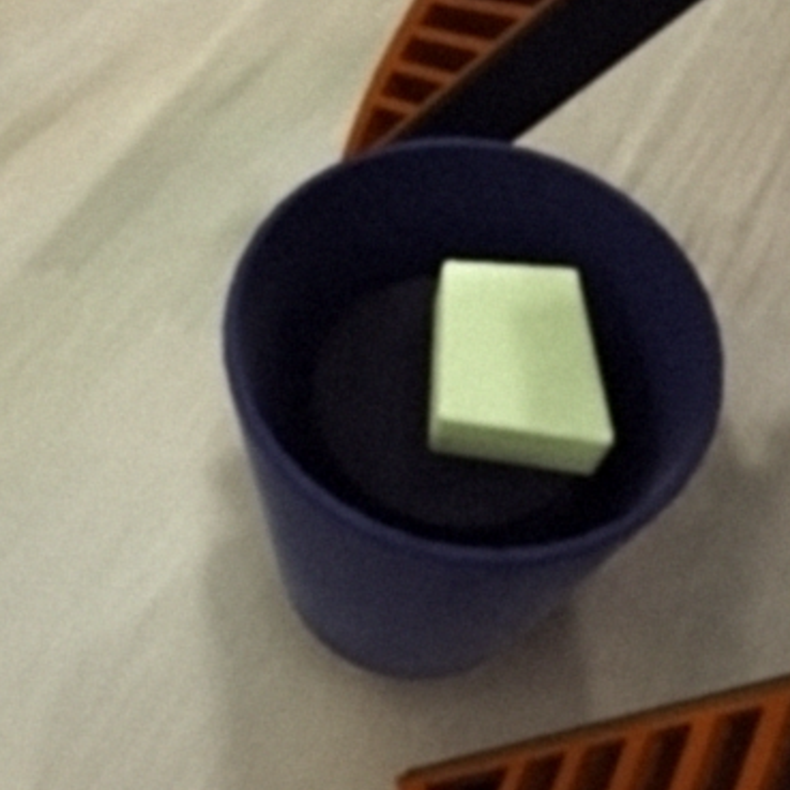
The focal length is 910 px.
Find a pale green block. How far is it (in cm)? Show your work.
Position in the image: (495, 326)
Opposite edges: (520, 464), (529, 268)
Span in pixels = √((529 - 520)² + (464 - 268)²) = 196 px
Physical span ≈ 3.2 cm
Distance = focal length × physical span / span in pixels = 910 × 3.2 / 196 = 14.9 cm
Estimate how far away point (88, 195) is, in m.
0.25
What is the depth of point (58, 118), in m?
0.26
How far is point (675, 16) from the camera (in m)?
0.15
